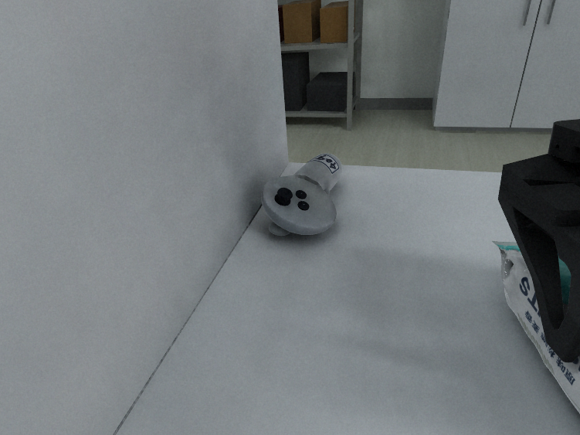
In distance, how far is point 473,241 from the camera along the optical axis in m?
0.336

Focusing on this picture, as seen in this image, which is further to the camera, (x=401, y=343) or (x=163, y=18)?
(x=401, y=343)

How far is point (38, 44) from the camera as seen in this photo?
0.467 ft

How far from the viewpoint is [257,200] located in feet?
1.295

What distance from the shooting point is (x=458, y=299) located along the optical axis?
28.2 centimetres

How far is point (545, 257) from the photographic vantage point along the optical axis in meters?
0.190

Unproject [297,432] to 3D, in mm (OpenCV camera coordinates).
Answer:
(3, 112, 206)

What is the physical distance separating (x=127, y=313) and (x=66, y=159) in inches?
3.63

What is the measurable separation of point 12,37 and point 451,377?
0.264 meters

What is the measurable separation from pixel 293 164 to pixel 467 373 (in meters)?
0.311

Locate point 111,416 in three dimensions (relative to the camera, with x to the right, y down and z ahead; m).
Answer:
(-0.097, 0.107, 0.204)

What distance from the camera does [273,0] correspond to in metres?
0.383

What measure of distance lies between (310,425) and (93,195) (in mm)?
161

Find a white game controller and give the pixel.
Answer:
[286, 208]

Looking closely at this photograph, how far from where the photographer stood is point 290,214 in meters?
0.335

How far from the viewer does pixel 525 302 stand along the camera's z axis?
9.21 inches

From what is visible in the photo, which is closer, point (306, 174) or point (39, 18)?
point (39, 18)

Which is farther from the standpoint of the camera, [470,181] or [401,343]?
[470,181]
